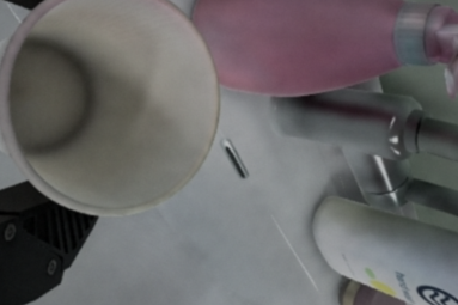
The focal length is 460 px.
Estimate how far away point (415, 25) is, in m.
0.214
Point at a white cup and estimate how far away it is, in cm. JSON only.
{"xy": [60, 89], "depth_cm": 20.6}
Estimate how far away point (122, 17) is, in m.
0.168
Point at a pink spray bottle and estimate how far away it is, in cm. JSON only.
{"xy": [246, 42], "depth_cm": 25.3}
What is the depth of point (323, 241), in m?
0.404
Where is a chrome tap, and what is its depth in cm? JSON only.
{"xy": [337, 120], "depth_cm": 31.5}
